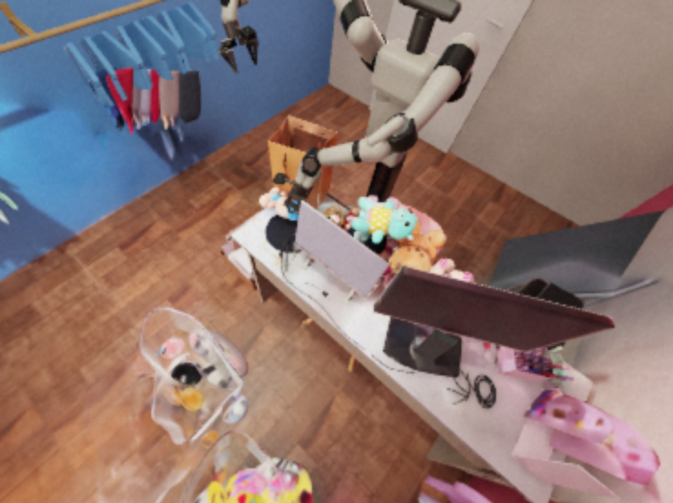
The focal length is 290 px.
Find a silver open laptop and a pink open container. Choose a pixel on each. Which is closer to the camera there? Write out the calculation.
Silver open laptop: at (336, 252), depth ≈ 92.5 cm
Pink open container: at (599, 440), depth ≈ 67.0 cm
Depths: 67.0 < 92.5
Answer: pink open container
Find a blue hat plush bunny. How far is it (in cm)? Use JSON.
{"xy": [276, 201], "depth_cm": 119.2}
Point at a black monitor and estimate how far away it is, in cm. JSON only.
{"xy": [528, 330], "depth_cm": 72.5}
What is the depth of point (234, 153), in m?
2.507
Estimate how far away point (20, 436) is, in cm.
145.8
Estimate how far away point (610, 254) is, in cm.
161.6
